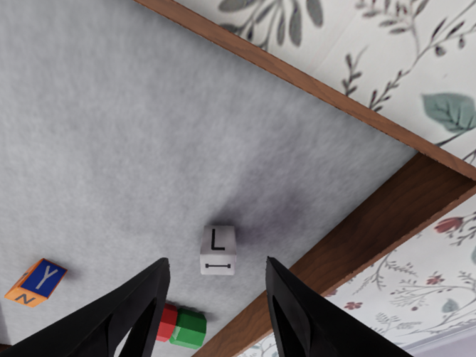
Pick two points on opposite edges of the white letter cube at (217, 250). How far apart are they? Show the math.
True size ~ 1.9 cm
Edges: (200, 250), (236, 250)
Apparent size = 236 - 200 = 36 px
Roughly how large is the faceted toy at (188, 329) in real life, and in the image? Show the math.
True size ~ 2.8 cm
Edges: (175, 325), (205, 334)
Apparent size = sqrt((205 - 175)**2 + (334 - 325)**2) = 31 px
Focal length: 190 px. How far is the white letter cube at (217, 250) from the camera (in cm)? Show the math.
Distance from the camera = focal length * true size / apparent size = 190 * 1.9 / 36 = 10.0 cm
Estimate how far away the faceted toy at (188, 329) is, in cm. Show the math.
Distance from the camera = focal length * true size / apparent size = 190 * 2.8 / 31 = 17.2 cm
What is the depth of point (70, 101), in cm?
8.0
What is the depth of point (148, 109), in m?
0.082
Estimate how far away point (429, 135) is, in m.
0.094
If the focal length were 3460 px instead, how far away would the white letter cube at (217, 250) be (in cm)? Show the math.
Distance from the camera = focal length * true size / apparent size = 3460 * 1.9 / 36 = 182.6 cm
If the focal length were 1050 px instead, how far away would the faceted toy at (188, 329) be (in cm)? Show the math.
Distance from the camera = focal length * true size / apparent size = 1050 * 2.8 / 31 = 94.8 cm
